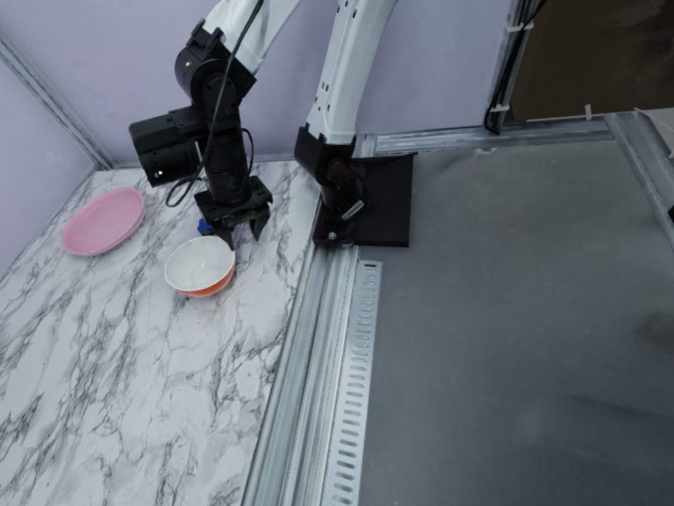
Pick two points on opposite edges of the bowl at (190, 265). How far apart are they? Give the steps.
Physical size ~ 11.9 cm
Edge pixels: (164, 266), (234, 266)
Size in the image = 234 - 164 = 70 px
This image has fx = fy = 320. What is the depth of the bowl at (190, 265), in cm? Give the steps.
Distance from the camera = focal length * physical size / size in the image = 320 * 11.9 / 70 = 54.4 cm
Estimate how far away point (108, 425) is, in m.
0.458
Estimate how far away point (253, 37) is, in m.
0.320
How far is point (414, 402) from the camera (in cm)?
38.2
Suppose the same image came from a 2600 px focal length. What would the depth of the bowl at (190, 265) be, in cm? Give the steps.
Distance from the camera = focal length * physical size / size in the image = 2600 * 11.9 / 70 = 442.0 cm
